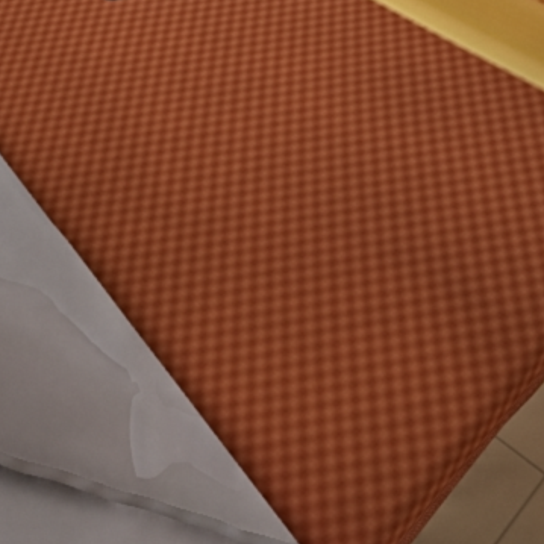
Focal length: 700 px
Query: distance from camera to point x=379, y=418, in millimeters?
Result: Close to 217 mm.
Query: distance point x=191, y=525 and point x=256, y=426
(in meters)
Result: Just about 0.037 m.
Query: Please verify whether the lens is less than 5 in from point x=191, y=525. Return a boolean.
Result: false
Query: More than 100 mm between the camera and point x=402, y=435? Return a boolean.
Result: true
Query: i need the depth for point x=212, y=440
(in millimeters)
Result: I'd estimate 207 mm.
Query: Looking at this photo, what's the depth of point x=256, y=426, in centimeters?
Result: Somewhere near 21.3 cm.
